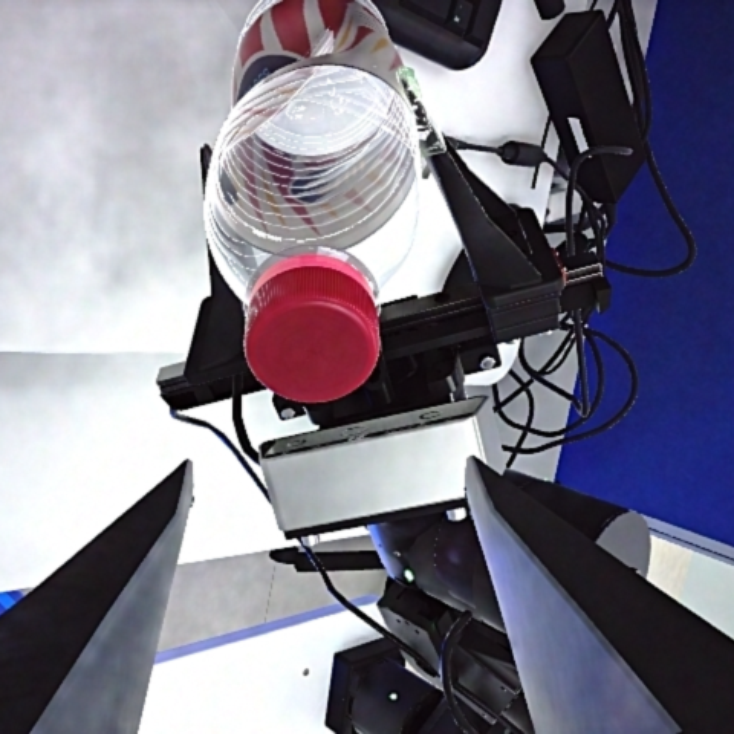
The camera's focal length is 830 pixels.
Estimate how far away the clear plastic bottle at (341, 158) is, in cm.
23.4
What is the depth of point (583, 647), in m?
0.102
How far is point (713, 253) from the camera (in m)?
0.703
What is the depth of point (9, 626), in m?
0.099
